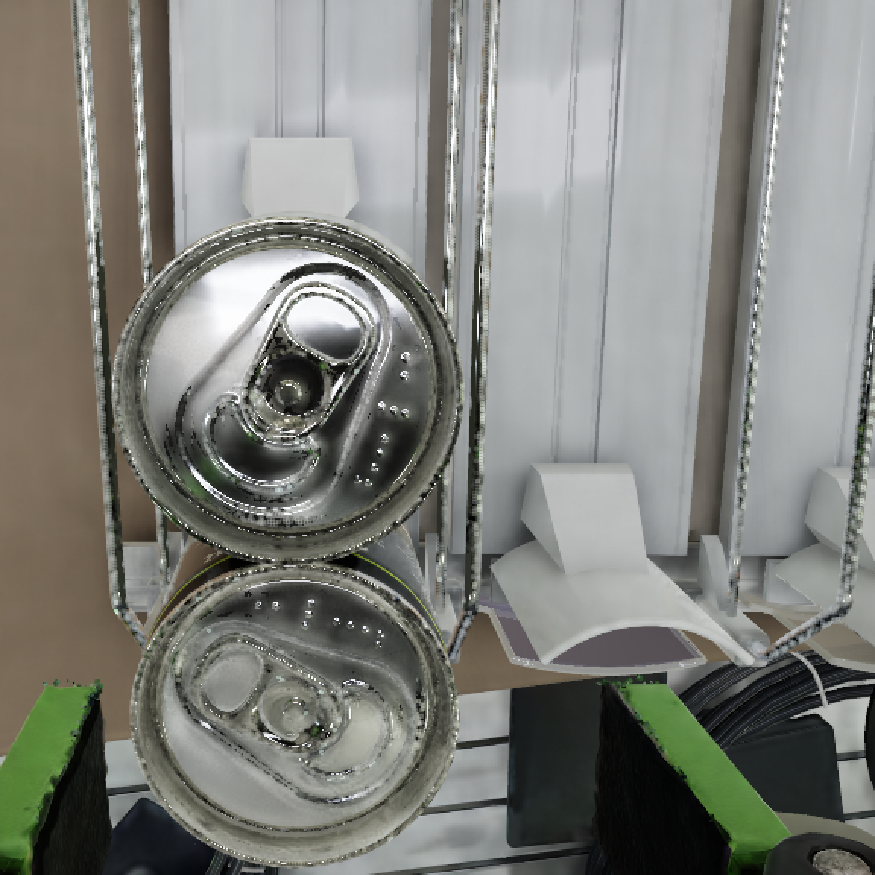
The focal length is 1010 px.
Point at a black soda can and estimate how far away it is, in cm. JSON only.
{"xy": [222, 694], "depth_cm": 16.2}
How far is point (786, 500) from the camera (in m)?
0.27
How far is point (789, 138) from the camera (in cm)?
25.1
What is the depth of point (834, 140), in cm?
25.1
